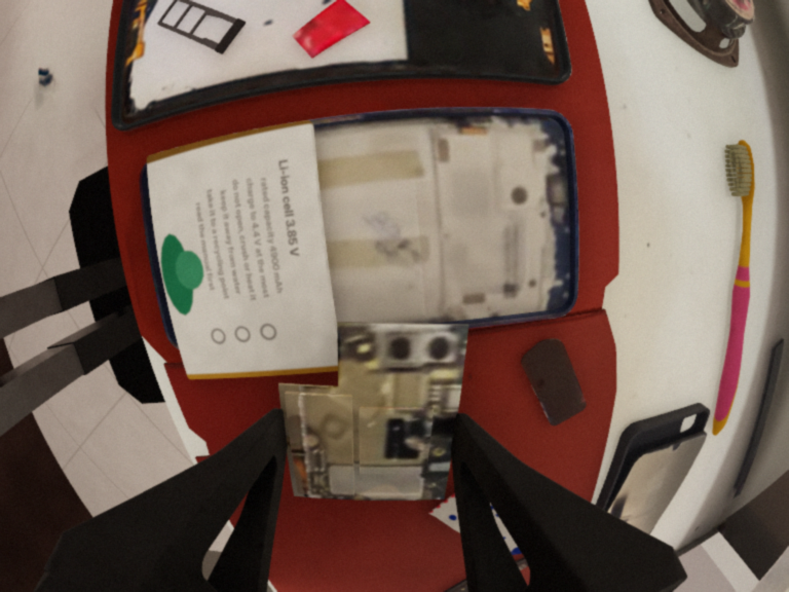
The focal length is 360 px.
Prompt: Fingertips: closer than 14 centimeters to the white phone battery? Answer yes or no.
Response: yes

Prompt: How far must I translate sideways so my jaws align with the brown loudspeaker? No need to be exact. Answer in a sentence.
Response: The left/right displacement of the brown loudspeaker relative to the tool tip is 14 centimeters right.

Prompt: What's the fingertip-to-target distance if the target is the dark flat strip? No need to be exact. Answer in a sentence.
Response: The distance separating the dark flat strip from the fingertips is 9 centimeters.

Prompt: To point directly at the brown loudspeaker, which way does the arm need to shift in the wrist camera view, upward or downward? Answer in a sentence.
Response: To be aimed dead at the brown loudspeaker, I should move in my camera view up.

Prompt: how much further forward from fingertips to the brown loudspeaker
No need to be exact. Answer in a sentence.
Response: In the pointing direction, the distance still to close between the jaws and the brown loudspeaker is 6 centimeters.

